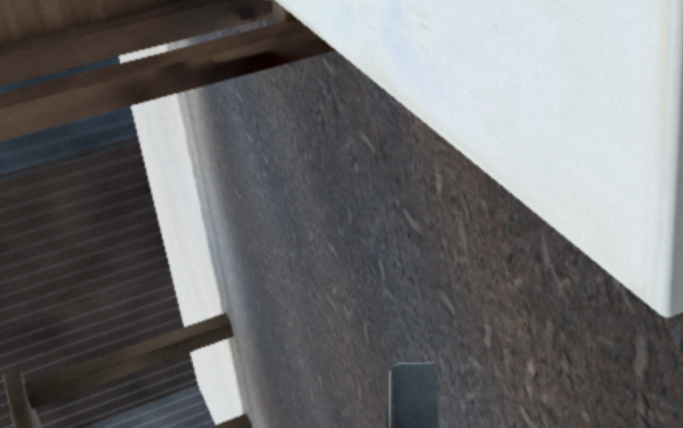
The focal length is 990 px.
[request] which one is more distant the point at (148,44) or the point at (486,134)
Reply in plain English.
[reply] My answer is the point at (148,44).
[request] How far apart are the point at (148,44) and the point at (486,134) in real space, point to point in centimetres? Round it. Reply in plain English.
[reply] Looks like 119 cm.
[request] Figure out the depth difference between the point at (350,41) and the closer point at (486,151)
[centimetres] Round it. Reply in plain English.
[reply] It's 9 cm farther away.
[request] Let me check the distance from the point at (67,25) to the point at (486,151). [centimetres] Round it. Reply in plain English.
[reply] It comes to 121 cm.
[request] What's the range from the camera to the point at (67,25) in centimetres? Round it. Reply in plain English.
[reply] 143 cm or so.
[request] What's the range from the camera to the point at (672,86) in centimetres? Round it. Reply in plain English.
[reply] Close to 23 cm.
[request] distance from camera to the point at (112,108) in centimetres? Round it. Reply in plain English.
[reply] That's 131 cm.
